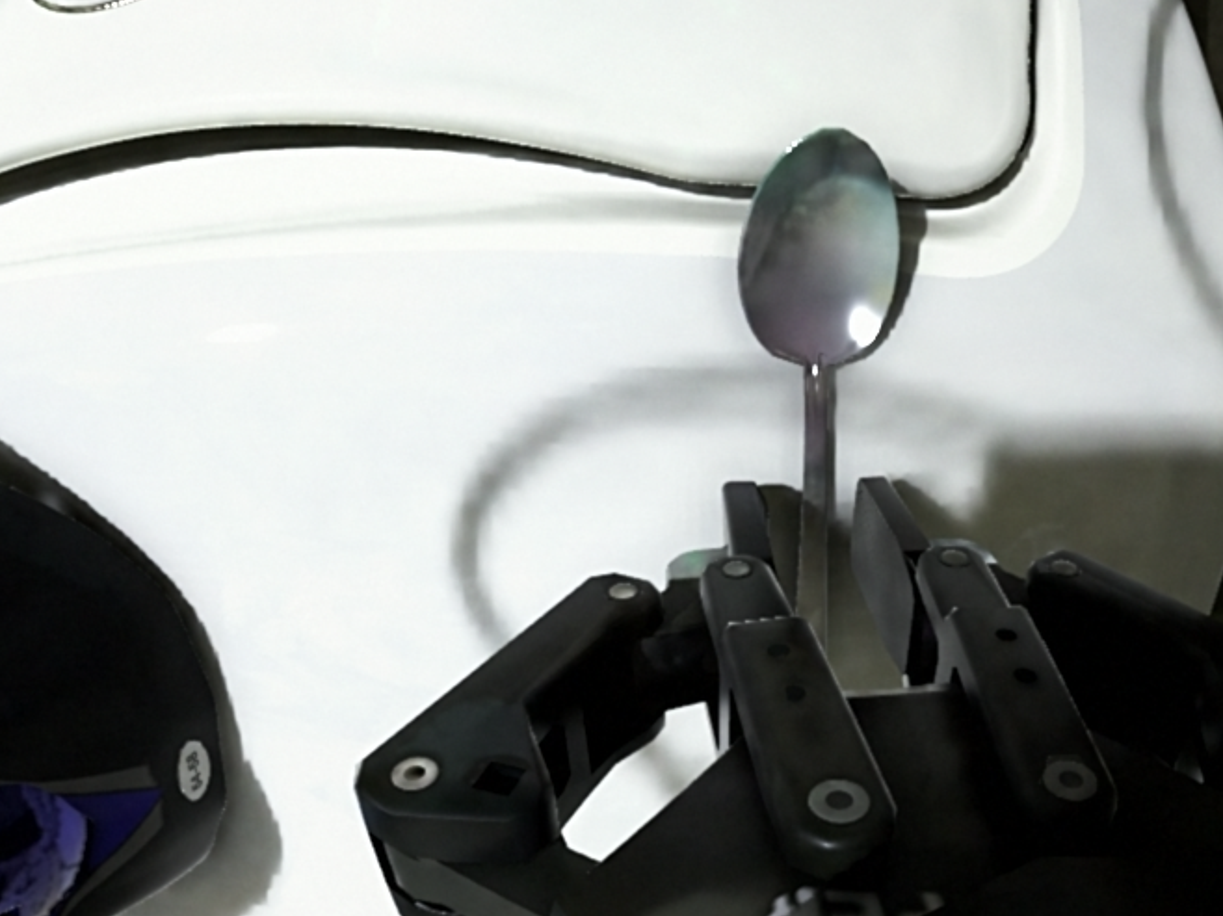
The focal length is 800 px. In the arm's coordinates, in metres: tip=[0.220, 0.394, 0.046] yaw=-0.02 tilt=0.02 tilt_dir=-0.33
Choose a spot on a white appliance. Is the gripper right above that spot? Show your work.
White appliance: pixel (722, 52)
Where the gripper would land: (794, 501)
Error right in the picture ≈ -0.013 m
Error up in the picture ≈ 0.104 m
Picture right, in the arm's axes = (cos(yaw), sin(yaw)) = (cos(-0.02), sin(-0.02)) = (1.000, -0.020)
Picture up, in the arm's axes = (-sin(yaw), cos(yaw)) = (0.020, 1.000)
Move = error right × picture right + error up × picture up = -0.013 × (1.000, -0.020) + 0.104 × (0.020, 1.000) = (-0.011, 0.104) m
New position = tip + move = (0.220, 0.394) + (-0.011, 0.104) = (0.209, 0.498) m
Distance to move = √((-0.011)² + 0.104²) = 0.105 m
Lined up (within 0.02 m)? 0.105 ≥ 0.02, so no
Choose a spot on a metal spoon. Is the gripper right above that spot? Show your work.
Metal spoon: pixel (816, 307)
Where the gripper would land: (794, 501)
Error right in the picture ≈ 0.005 m
Error up in the picture ≈ 0.045 m
Picture right, in the arm's axes = (cos(yaw), sin(yaw)) = (cos(-0.02), sin(-0.02)) = (1.000, -0.020)
Picture up, in the arm's axes = (-sin(yaw), cos(yaw)) = (0.020, 1.000)
Move = error right × picture right + error up × picture up = 0.005 × (1.000, -0.020) + 0.045 × (0.020, 1.000) = (0.006, 0.045) m
New position = tip + move = (0.220, 0.394) + (0.006, 0.045) = (0.226, 0.439) m
Distance to move = √(0.006² + 0.045²) = 0.045 m
Lined up (within 0.02 m)? 0.045 ≥ 0.02, so no
